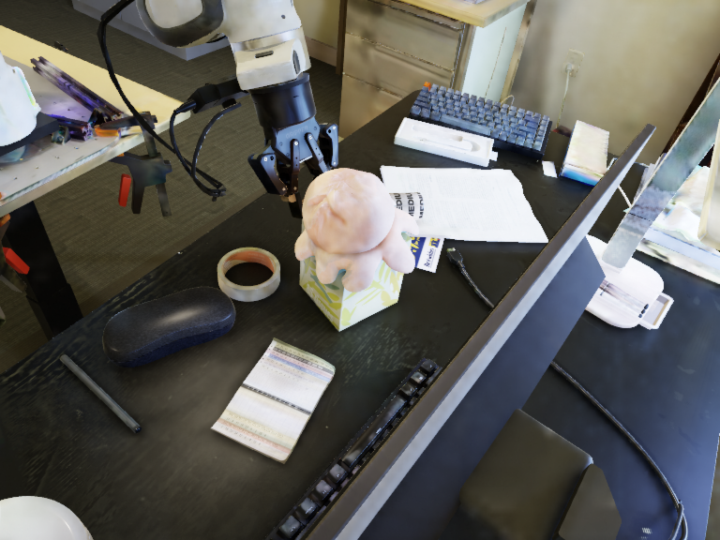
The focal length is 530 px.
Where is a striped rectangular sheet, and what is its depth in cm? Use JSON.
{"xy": [290, 389], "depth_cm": 67.6}
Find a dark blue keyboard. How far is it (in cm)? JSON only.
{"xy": [465, 109], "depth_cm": 121.0}
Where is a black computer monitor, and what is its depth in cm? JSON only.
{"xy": [470, 471], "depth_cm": 35.1}
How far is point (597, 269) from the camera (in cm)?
50.1
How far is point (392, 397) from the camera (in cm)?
66.0
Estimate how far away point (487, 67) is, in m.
2.232
